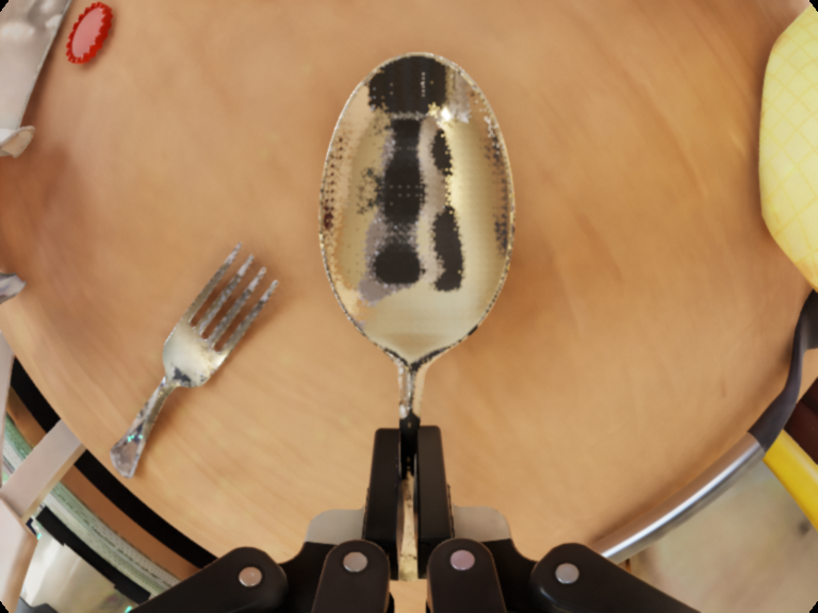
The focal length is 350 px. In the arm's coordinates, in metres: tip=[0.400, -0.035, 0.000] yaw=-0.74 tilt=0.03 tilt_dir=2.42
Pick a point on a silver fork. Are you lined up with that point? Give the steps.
Silver fork: pixel (199, 363)
Spot straight below the gripper: (412, 382)
Error right in the image ≈ -0.090 m
Error up in the image ≈ 0.005 m
Image right, in the arm's axes = (cos(yaw), sin(yaw)) = (cos(-0.74), sin(-0.74)) = (0.738, -0.674)
Image up, in the arm's axes = (-sin(yaw), cos(yaw)) = (0.674, 0.738)
Move = error right · image right + error up · image up = -0.090 · (0.738, -0.674) + 0.005 · (0.674, 0.738) = (-0.063, 0.064) m
Goal = tip + move = (0.400, -0.035) + (-0.063, 0.064) = (0.337, 0.029) m
Length of the move = √((-0.063)² + 0.064²) = 0.090 m
Lined up (within 0.02 m)? 0.090 ≥ 0.02, so no
